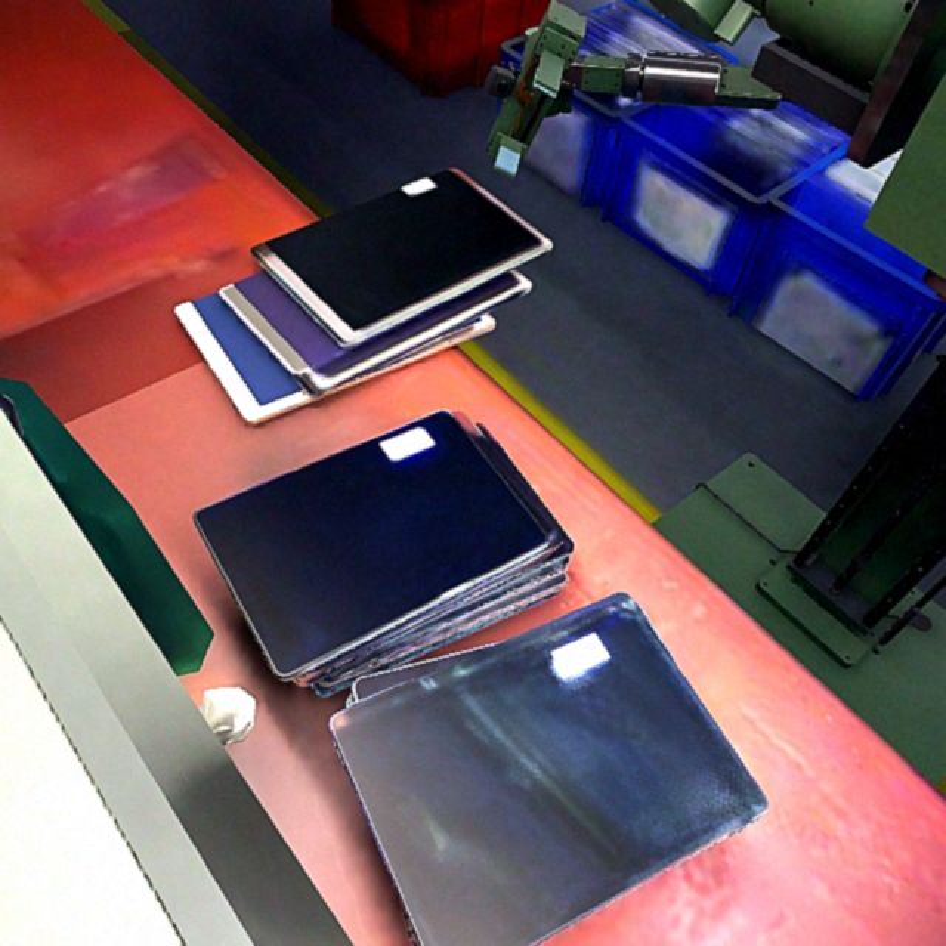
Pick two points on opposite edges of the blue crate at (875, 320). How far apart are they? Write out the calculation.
Actual span ~ 52.8 cm
Edges: (768, 194), (887, 396)
Apparent span = sqrt((887 - 768)**2 + (396 - 194)**2) = 234 px
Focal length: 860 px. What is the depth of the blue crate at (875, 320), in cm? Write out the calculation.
Distance from the camera = focal length * actual span / apparent span = 860 * 52.8 / 234 = 194.1 cm
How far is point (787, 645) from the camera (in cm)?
122.8
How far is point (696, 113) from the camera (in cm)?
201.8
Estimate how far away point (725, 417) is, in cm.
184.3
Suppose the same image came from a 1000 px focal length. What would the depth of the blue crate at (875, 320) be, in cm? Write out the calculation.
Distance from the camera = focal length * actual span / apparent span = 1000 * 52.8 / 234 = 225.6 cm
